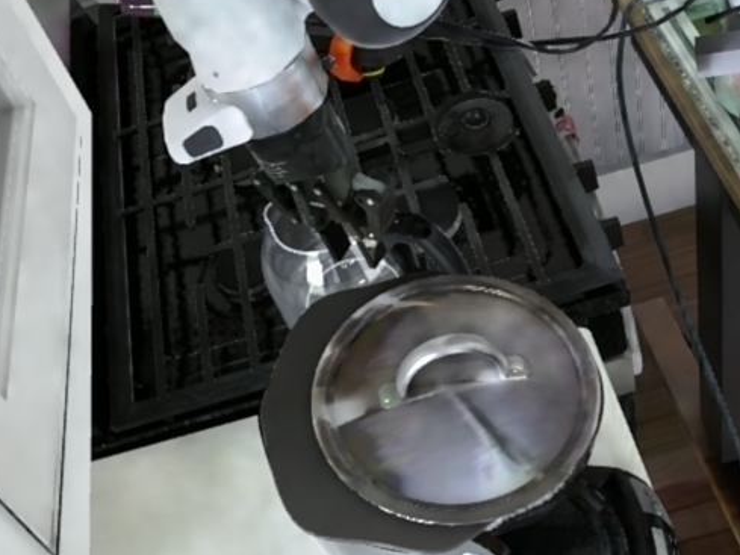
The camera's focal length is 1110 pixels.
Between the pot lid near column 416, row 436 and the stove near column 133, row 412, which is nearer the lens? The pot lid sits closer.
Of the two, the spot at column 671, row 21 and the spot at column 592, row 443, which one is farther back? The spot at column 671, row 21 is further.
Tell me if the spot at column 159, row 375 is nearer to the camera than 67 centimeters. Reply YES or NO. NO
Am I right that the spot at column 380, row 232 is closer to the camera than the spot at column 652, row 371, or not? Reply YES or NO. YES
How long would a straight line from the spot at column 671, row 21 to the pot lid near column 416, row 436 be? Answer in cm. Just about 88.7 centimeters.
What distance is the spot at column 47, row 31 from the camera at? Answer in cm. Estimated at 137.4 centimeters.
